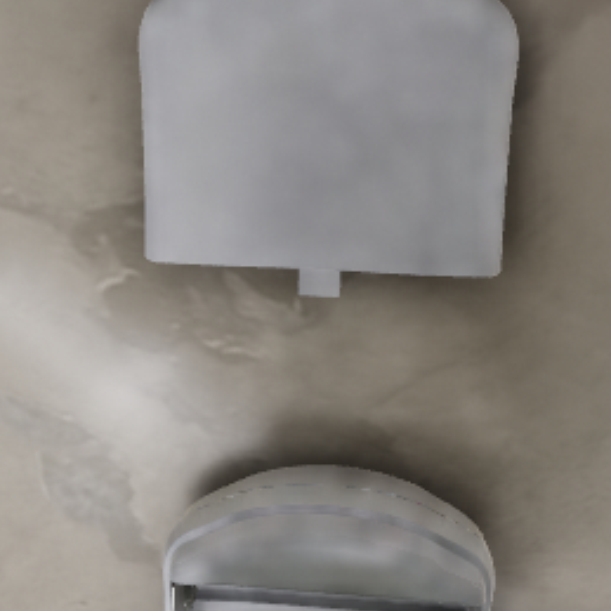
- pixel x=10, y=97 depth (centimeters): 9.8
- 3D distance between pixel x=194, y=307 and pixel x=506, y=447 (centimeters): 5.5
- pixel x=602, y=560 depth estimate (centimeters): 11.3
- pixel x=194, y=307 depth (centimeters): 10.6
